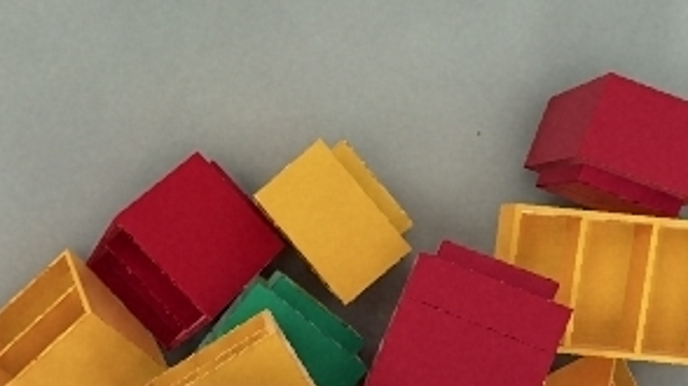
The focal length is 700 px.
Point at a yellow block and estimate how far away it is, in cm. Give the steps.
Position in the image: (340, 223)
Edges: (292, 162), (384, 271)
Size in pixels = √((384 - 292)² + (271 - 162)²) = 143 px
Real size ≈ 3.1 cm
Distance from the camera = focal length × real size / size in pixels = 700 × 3.1 / 143 = 15.2 cm
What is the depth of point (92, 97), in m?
0.18
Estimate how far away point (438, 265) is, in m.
0.14
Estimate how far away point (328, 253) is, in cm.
15.5
